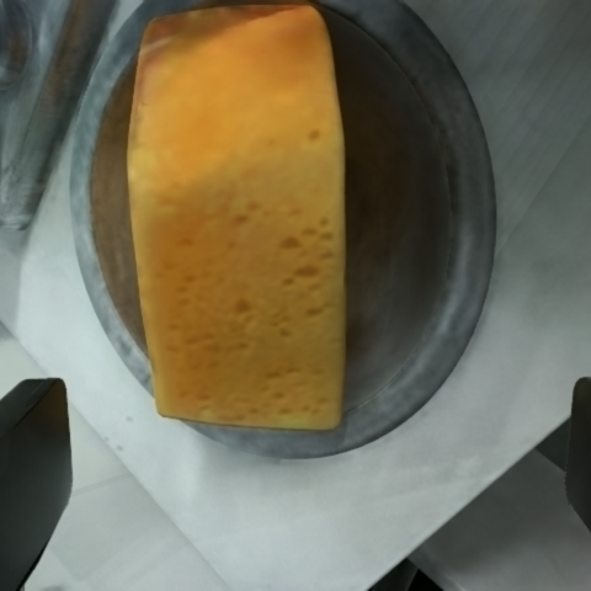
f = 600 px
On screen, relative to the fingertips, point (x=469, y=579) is lower.
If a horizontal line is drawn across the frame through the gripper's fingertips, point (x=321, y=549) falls below it.
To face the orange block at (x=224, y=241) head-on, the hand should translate 1.9 cm left and 2.5 cm up.
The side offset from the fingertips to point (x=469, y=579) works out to 9.2 cm right.
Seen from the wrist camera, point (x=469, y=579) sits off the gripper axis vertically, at 15.7 cm down.
